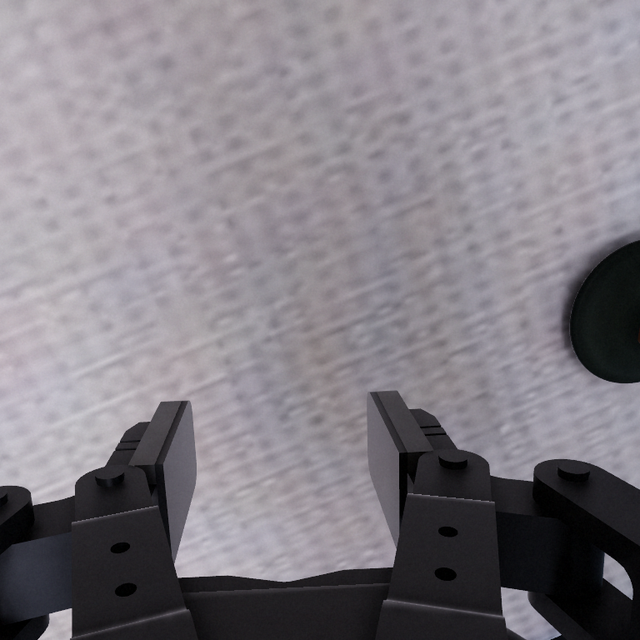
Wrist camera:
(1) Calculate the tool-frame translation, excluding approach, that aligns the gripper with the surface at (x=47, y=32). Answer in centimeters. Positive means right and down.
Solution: [-7.3, -10.5]
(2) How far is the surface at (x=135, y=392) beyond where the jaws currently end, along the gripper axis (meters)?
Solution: 0.093
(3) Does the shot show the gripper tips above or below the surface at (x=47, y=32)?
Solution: below
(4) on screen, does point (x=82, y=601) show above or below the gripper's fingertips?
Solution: below
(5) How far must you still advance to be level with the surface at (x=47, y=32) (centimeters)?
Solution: 7.7
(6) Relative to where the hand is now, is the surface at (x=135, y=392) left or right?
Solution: left
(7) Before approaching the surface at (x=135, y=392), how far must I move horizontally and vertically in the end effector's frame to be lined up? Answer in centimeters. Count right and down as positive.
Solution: [-5.5, 2.1]
